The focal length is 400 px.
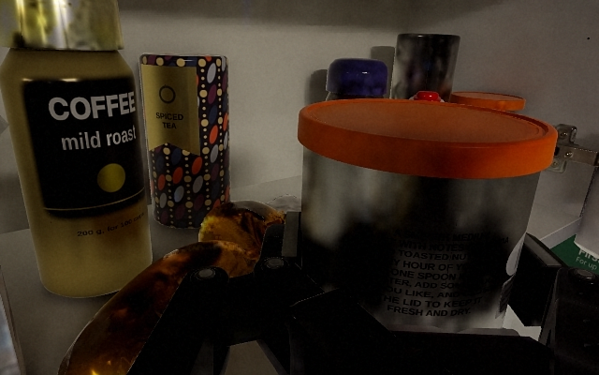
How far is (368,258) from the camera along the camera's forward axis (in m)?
0.109

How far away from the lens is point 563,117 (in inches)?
16.66

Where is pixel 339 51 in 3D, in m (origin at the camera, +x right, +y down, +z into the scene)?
(0.049, -0.169, 0.498)

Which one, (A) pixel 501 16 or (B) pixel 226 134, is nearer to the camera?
(B) pixel 226 134

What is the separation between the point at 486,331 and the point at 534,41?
0.444 metres

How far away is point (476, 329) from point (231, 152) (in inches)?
15.09

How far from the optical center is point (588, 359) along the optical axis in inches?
2.94

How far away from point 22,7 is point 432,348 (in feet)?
0.798

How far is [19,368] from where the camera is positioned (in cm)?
17.3

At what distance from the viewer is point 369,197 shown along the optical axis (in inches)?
4.08

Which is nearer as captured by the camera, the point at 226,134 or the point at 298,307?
the point at 298,307

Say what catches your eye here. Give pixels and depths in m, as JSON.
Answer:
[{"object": "tea tin", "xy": [178, 90], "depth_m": 0.320}, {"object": "orange lid", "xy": [474, 152], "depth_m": 0.092}]

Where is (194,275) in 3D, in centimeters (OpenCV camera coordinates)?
(-2.8, 2.3, 10.6)

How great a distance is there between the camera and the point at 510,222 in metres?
0.105

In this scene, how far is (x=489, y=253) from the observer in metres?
0.106

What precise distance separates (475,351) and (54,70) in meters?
0.233

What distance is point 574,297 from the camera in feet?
0.331
